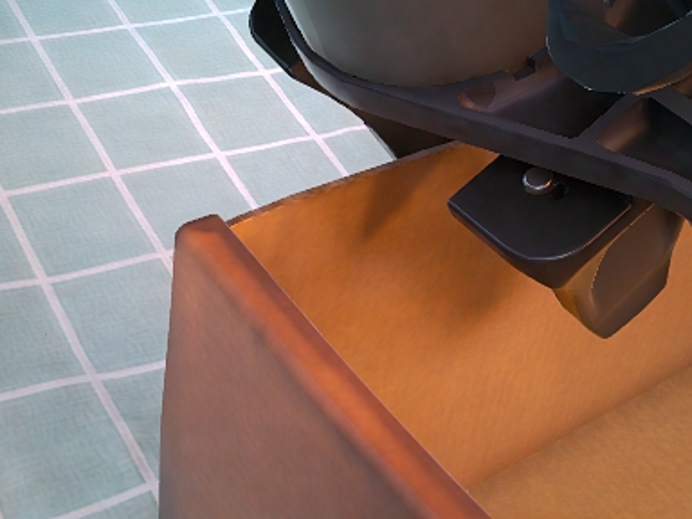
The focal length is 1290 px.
### camera distance: pixel (274,370) less than pixel (101,321)? Answer yes or no.
yes

### Need the closer of pixel (534,199) and pixel (103,294) to the camera.
pixel (534,199)

### Does pixel (516,36) or pixel (51,163) sit farther from the camera?
pixel (51,163)

### How far away does pixel (561,233) sit from the point where this was shot? No need to be exact.
0.20 metres

